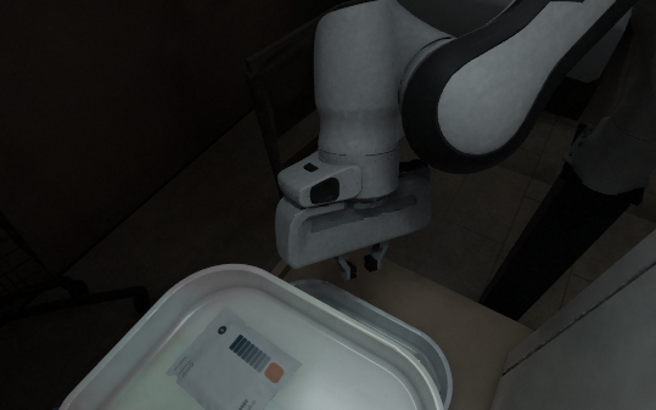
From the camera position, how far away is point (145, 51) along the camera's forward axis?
1789 millimetres

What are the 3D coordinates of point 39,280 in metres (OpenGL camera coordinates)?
(-1.301, -0.355, -1.750)

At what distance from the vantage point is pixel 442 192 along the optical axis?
6.370 ft

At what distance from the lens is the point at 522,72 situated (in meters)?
0.242

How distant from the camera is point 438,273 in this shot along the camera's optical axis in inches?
64.51

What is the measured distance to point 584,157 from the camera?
76.6 centimetres

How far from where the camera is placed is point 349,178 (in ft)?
1.182

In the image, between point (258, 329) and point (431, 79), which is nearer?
point (431, 79)

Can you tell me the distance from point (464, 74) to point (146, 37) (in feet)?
6.175

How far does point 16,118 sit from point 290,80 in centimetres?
101.3

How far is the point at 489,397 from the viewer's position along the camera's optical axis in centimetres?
53.7

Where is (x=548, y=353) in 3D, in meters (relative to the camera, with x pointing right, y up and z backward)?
(0.258, -0.173, -0.383)

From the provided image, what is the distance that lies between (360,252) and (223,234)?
1304mm

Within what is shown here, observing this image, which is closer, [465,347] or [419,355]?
[419,355]

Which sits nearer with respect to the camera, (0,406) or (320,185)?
(320,185)

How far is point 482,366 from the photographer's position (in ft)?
1.863

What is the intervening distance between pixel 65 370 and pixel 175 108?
1.312m

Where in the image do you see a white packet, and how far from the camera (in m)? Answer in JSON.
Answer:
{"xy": [248, 368], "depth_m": 0.400}
